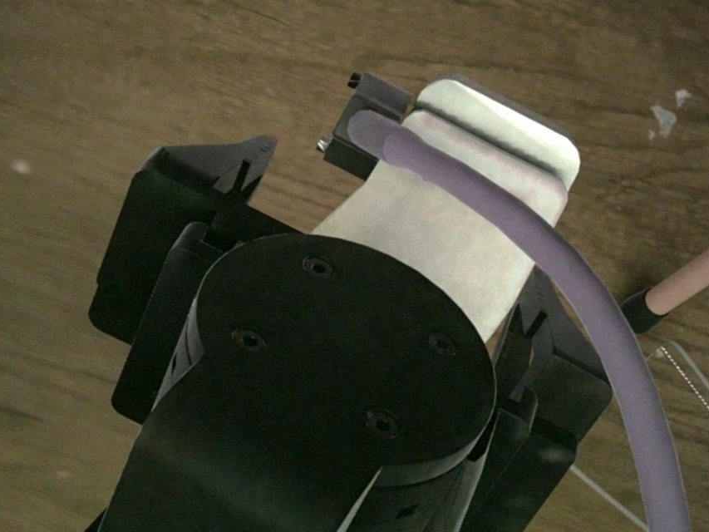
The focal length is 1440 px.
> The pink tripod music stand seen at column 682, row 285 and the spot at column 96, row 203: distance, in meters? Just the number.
0.286
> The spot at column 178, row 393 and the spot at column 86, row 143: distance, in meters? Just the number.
0.503
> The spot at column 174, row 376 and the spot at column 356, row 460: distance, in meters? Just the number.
0.040
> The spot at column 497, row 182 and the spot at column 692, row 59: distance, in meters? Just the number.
0.409
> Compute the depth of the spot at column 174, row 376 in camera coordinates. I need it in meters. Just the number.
0.254
